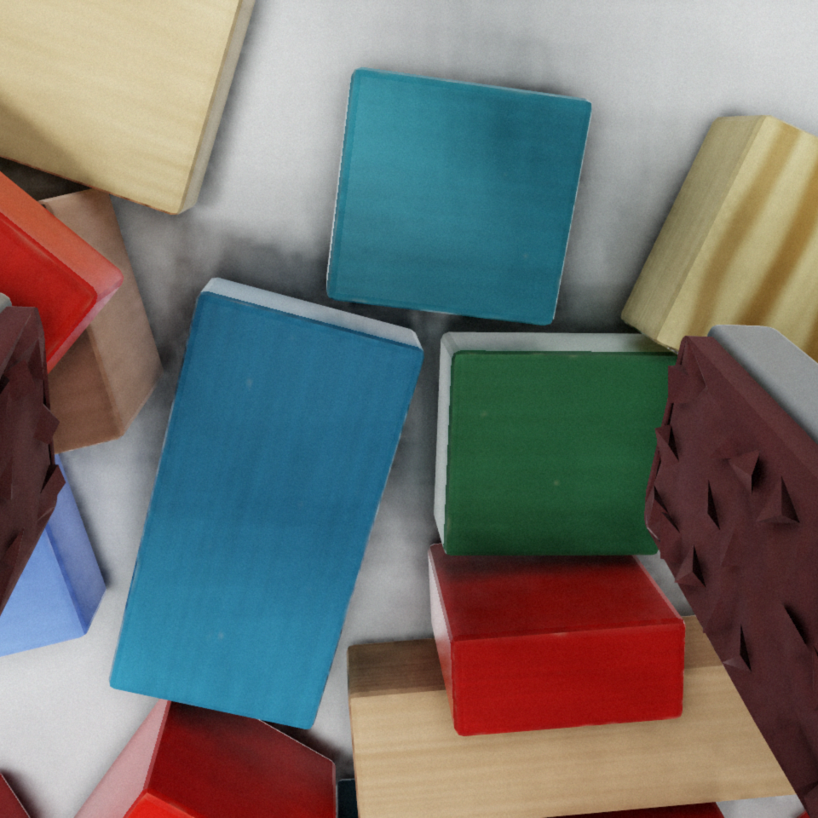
<question>The teal square block @ (x=483, y=204) is how far from the camera?</question>
<answer>about 0.115 m</answer>
<question>how far to strafe and how far to raise or lower to aim at the teal square block @ (x=483, y=204)</question>
<answer>0.016 m to the right / 0.005 m up</answer>
<question>In camera terms, does the TCP go up or down to point at the spot at pixel (x=295, y=545)?</question>
<answer>down</answer>
<question>How far away along the pointing direction is the spot at pixel (x=295, y=545) from the gripper fingertips?</question>
<answer>about 0.040 m</answer>
<question>lateral delta fingertips to the spot at pixel (x=295, y=545)</question>
<answer>0.008 m to the left</answer>
